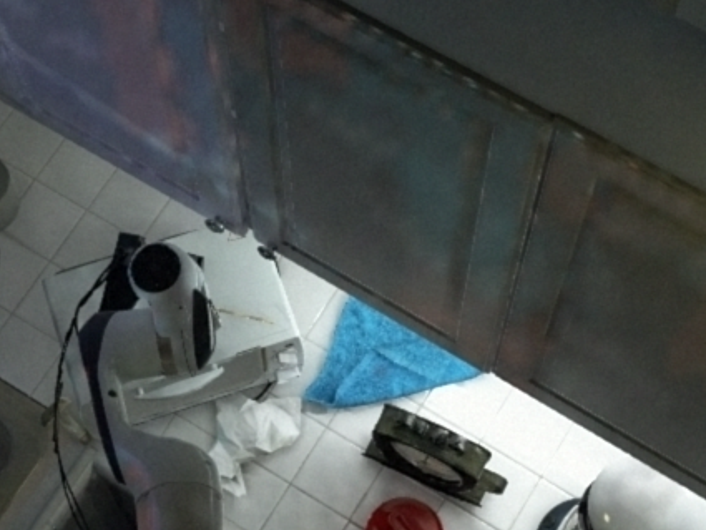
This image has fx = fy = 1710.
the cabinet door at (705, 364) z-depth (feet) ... 6.2
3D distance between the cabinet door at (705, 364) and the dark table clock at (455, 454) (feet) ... 2.5
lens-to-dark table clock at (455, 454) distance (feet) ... 8.5
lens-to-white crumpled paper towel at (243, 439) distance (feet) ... 9.0
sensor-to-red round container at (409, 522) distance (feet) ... 8.8
